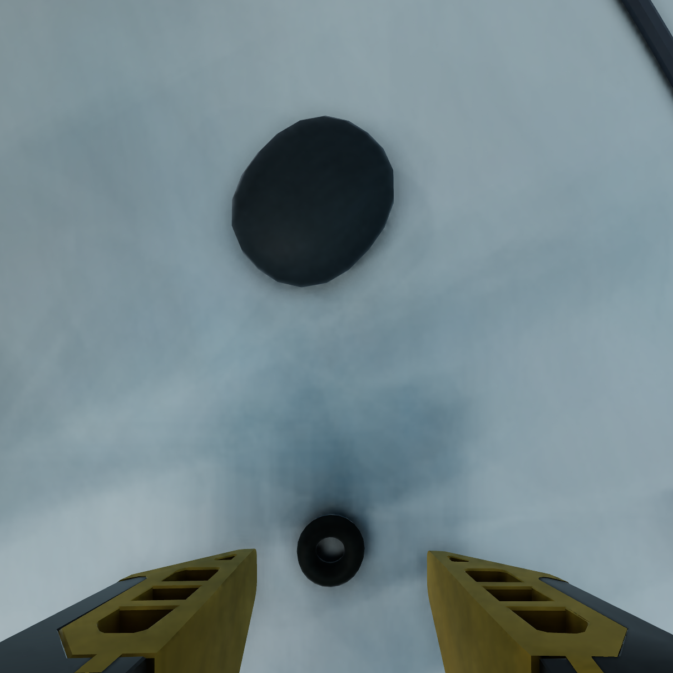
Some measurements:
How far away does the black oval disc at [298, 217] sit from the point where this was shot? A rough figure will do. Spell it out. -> Four inches
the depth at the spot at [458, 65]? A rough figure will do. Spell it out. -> Five inches
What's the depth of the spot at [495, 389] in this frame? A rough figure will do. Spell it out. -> Five inches
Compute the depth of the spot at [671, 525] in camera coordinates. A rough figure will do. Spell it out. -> Five inches
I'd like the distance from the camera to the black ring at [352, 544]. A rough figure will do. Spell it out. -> Four inches
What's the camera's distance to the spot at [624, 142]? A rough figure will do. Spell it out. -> Five inches
